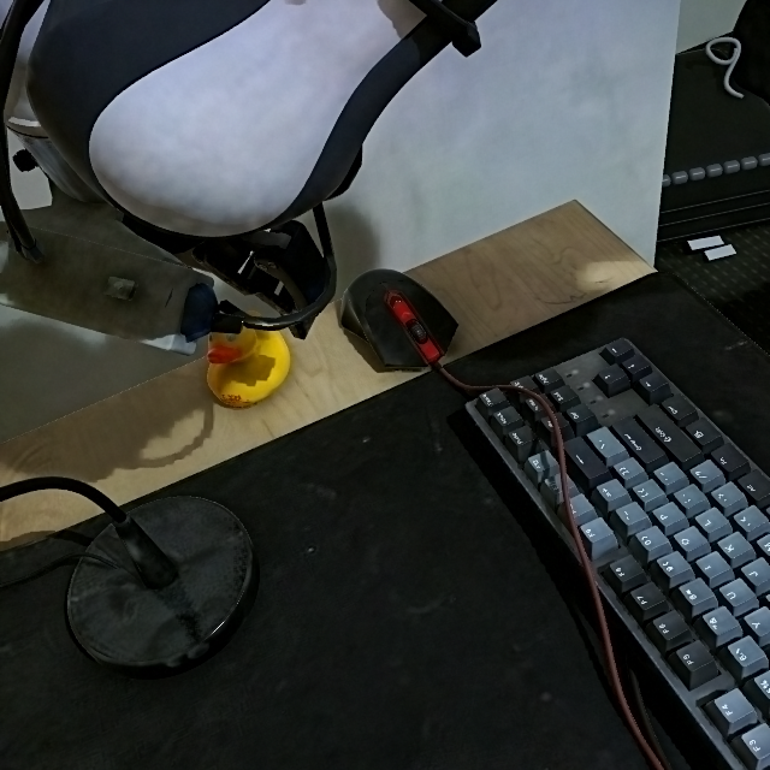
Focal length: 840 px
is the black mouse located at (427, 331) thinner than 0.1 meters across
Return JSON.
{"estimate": true}

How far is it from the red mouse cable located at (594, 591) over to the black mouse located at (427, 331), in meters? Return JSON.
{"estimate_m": 0.243}

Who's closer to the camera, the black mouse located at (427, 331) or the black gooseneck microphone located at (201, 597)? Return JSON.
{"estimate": "black gooseneck microphone"}

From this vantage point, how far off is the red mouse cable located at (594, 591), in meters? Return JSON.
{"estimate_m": 0.464}

